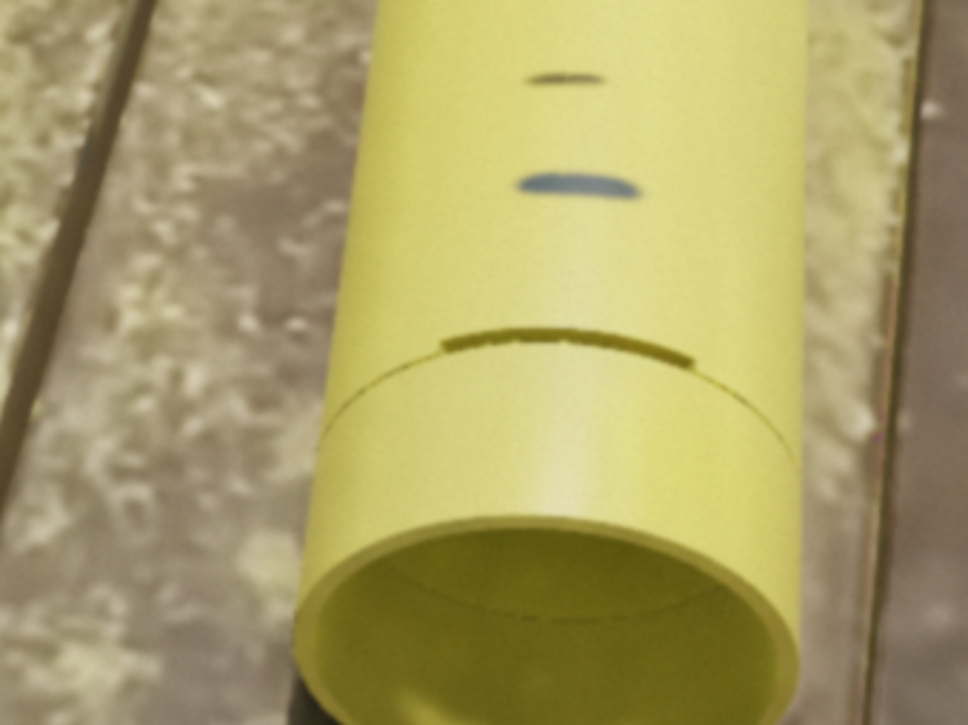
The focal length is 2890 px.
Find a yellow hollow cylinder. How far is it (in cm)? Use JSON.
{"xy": [441, 692], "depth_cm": 31.6}
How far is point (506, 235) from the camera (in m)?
0.29
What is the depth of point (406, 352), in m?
0.29
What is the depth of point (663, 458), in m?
0.28
